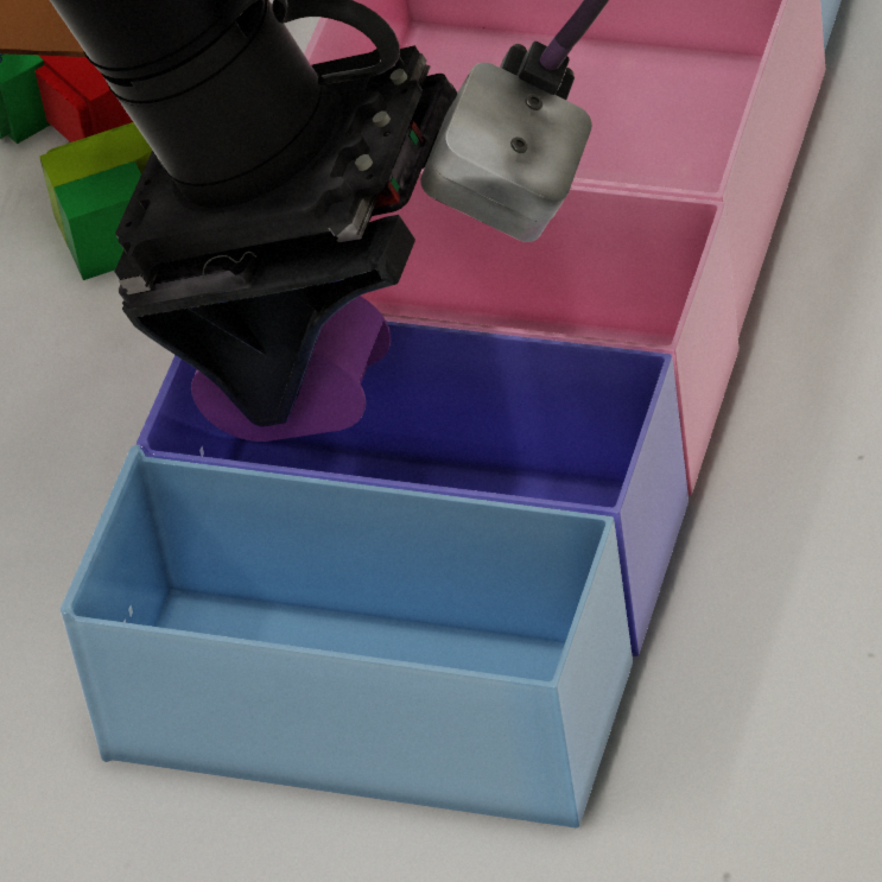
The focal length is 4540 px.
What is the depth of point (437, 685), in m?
1.44
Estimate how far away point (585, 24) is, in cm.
140.2
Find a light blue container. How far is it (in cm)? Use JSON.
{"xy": [392, 614], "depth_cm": 154.1}
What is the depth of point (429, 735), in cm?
146.5
